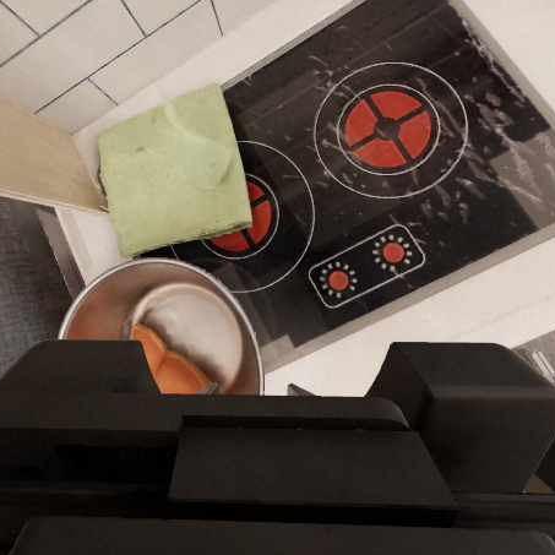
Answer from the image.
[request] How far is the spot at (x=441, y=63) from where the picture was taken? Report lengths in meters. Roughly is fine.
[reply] 0.18 meters
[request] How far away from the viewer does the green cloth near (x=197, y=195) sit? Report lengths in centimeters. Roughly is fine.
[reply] 19 centimeters
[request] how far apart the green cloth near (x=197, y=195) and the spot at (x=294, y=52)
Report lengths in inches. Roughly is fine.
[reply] 5 inches
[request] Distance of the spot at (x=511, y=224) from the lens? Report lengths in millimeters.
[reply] 189 millimeters
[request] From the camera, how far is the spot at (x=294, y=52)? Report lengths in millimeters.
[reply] 184 millimeters
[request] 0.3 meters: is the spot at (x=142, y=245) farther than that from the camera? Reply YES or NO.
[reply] NO
